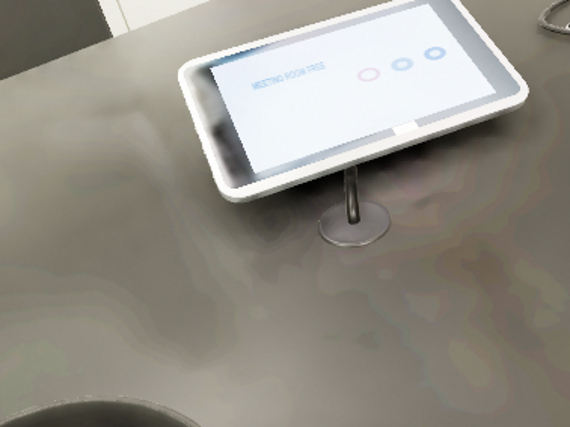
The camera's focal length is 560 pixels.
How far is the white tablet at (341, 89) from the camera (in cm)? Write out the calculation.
Actual span: about 26.7 cm
Endpoints: (199, 137), (491, 40)
Span in the image = sqrt((491 - 199)^2 + (137 - 40)^2) = 308 px
Distance from the camera = focal length * actual span / span in the image = 560 * 26.7 / 308 = 48.5 cm
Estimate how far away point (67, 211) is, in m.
0.499
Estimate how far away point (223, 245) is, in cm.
42.5
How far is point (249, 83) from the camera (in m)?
0.475
